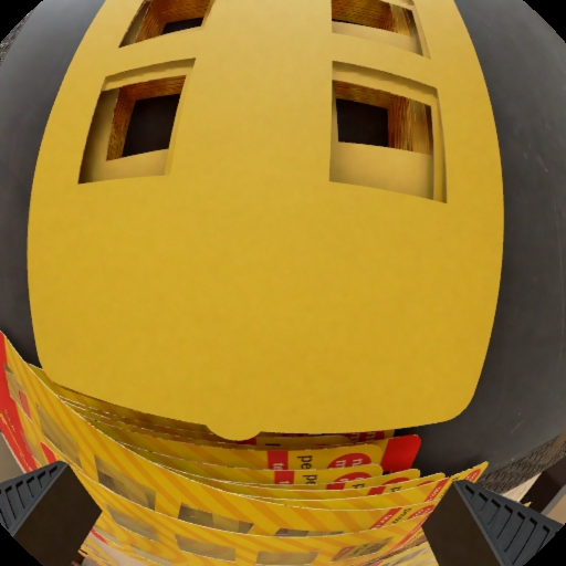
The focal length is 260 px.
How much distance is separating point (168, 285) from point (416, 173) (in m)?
0.077

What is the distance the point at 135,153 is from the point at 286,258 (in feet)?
0.272

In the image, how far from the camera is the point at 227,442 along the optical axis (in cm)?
9.7

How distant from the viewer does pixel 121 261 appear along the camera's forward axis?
0.060 metres

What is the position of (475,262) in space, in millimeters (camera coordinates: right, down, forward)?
(58, -6, 61)

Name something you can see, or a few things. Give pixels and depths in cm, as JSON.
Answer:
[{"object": "yellow cardboard sheet", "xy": [169, 310], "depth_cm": 6.2}]

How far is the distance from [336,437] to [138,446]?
97mm

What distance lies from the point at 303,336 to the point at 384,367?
25 mm

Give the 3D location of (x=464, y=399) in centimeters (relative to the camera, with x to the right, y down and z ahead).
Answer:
(6.3, 4.1, 6.7)

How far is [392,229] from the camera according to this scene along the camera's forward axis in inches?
2.37

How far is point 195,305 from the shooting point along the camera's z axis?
0.202ft

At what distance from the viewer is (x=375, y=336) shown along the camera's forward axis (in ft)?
0.208

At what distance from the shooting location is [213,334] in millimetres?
63

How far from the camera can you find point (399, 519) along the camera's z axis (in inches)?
3.87

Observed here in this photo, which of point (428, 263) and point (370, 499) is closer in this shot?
point (428, 263)

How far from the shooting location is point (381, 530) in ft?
0.318

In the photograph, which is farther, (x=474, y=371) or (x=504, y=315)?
(x=504, y=315)
